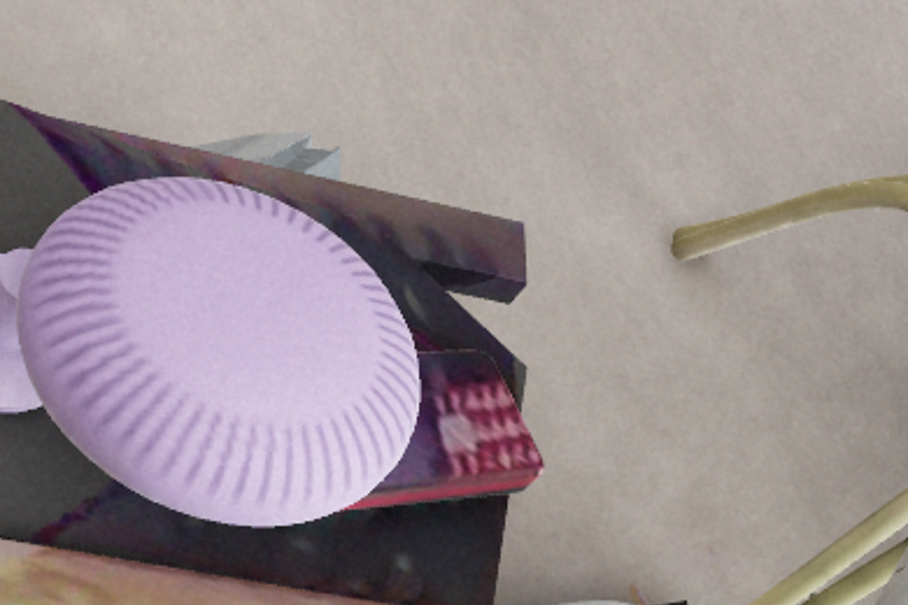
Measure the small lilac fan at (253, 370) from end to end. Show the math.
Real span ~ 16.6 cm
Endpoints: (19, 249), (404, 449)
Apparent span = sqrt((404 - 19)**2 + (449 - 249)**2) = 434 px
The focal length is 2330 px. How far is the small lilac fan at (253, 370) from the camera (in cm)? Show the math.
Distance = focal length * real span / apparent span = 2330 * 16.6 / 434 = 89.1 cm
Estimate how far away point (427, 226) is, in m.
1.068
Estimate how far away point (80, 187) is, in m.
1.005
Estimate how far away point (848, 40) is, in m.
1.715
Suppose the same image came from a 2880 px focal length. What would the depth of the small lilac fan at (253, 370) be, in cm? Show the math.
Distance = focal length * real span / apparent span = 2880 * 16.6 / 434 = 110.2 cm
